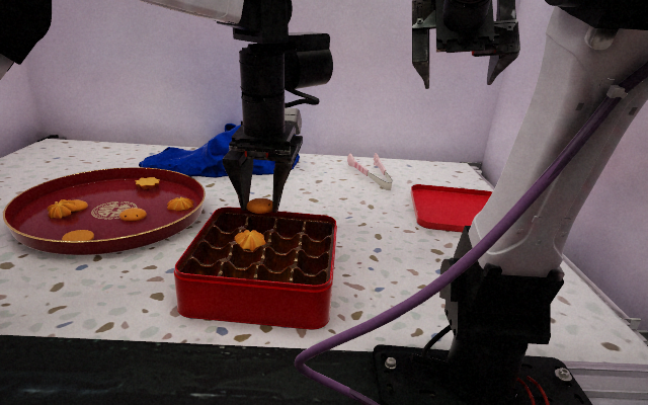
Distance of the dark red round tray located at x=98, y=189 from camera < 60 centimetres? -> No
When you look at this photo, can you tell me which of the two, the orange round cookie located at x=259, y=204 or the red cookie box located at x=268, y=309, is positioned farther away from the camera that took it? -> The orange round cookie
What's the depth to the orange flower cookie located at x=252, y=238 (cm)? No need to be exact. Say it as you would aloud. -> Fifty-five centimetres
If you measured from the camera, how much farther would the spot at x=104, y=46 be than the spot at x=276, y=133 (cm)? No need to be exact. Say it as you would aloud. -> Forty-five centimetres
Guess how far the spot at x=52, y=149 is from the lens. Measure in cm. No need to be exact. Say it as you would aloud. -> Ninety-nine centimetres
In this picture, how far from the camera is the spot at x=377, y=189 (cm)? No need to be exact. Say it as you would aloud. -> Eighty-nine centimetres
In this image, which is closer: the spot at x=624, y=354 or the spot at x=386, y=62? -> The spot at x=624, y=354
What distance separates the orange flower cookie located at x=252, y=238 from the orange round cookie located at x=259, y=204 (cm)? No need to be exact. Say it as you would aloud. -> Five centimetres
